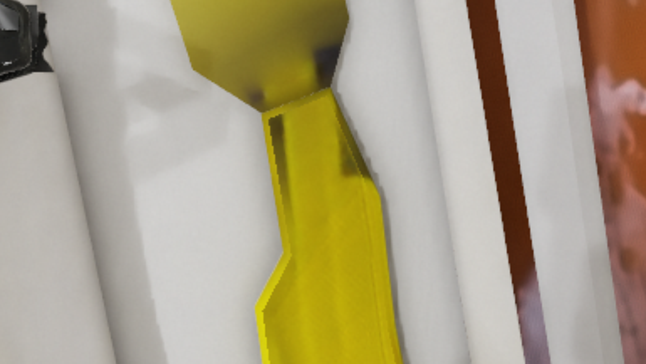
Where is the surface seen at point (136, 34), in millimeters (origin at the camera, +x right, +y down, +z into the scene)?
(-60, -48, 262)

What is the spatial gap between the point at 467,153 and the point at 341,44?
65mm

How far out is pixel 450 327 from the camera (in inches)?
10.94

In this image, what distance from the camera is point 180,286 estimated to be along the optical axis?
0.274 metres

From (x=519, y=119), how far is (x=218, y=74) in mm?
112

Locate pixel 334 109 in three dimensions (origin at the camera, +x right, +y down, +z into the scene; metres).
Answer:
(0.004, -0.023, 0.258)

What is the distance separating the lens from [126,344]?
0.905 feet

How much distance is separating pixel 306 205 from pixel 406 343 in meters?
0.060

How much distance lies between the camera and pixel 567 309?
184mm

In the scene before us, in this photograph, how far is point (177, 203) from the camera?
0.270 m

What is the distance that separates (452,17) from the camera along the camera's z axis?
20.4 cm

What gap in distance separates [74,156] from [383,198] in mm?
102

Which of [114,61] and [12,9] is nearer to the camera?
[12,9]

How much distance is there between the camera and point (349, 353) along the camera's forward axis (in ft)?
0.881

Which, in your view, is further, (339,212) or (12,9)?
(339,212)

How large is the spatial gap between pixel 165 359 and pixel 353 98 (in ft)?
0.355

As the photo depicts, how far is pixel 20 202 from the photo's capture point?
22.6 centimetres

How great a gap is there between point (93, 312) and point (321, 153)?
0.089m

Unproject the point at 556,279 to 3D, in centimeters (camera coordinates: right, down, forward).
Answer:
(5.3, 2.2, 18.5)

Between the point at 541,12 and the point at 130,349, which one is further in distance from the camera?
the point at 130,349

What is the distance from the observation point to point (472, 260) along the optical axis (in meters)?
0.241
